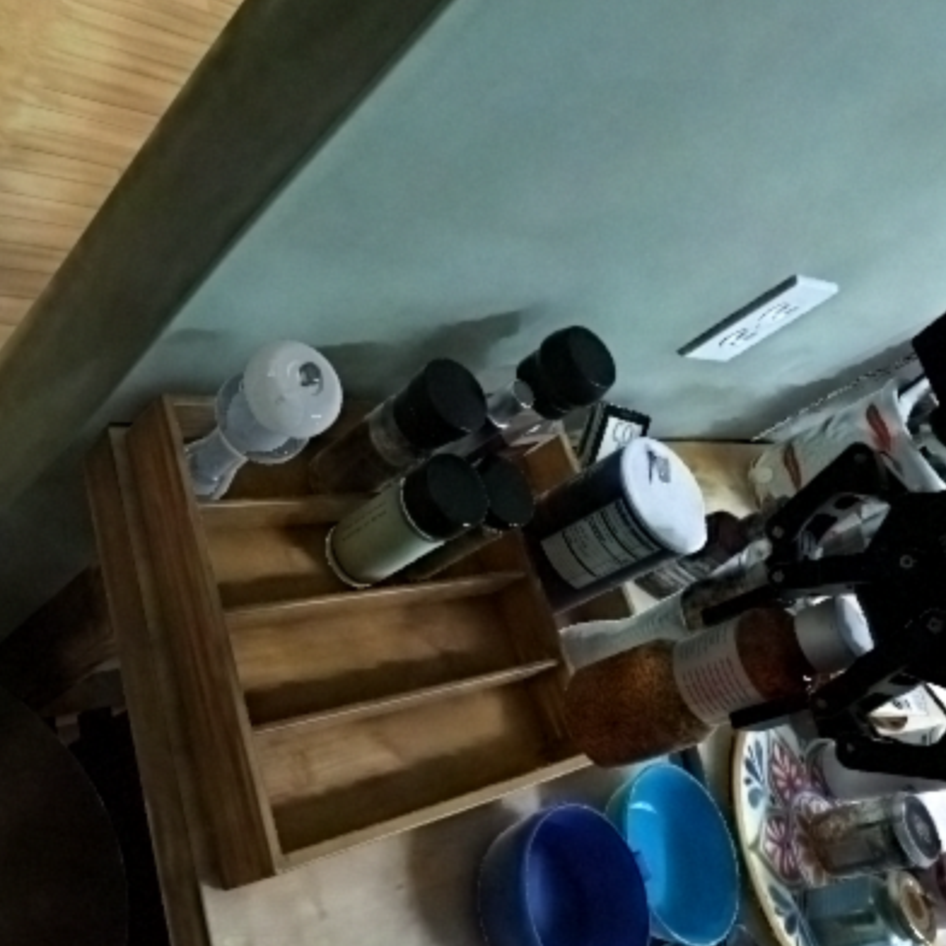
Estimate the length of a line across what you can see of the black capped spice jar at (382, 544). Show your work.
True size ~ 4.5 cm
Edge pixels: (359, 509), (398, 569)
Size in the image = sqrt((398 - 359)**2 + (569 - 509)**2) = 72 px
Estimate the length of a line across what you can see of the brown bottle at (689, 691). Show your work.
True size ~ 4.7 cm
Edge pixels: (668, 637), (707, 738)
Size in the image = sqrt((707 - 668)**2 + (738 - 637)**2) = 108 px
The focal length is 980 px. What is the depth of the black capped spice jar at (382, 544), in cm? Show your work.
Depth = focal length * true size / size in the image = 980 * 4.5 / 72 = 61.2 cm
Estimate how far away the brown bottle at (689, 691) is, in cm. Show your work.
Depth = focal length * true size / size in the image = 980 * 4.7 / 108 = 42.6 cm
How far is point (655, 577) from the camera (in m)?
0.838
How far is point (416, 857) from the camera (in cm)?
58.9
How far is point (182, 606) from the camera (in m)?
0.543
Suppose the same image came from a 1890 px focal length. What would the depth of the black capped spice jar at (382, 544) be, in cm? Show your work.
Depth = focal length * true size / size in the image = 1890 * 4.5 / 72 = 118.1 cm
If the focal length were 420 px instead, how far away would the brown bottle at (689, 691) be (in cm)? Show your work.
Depth = focal length * true size / size in the image = 420 * 4.7 / 108 = 18.3 cm
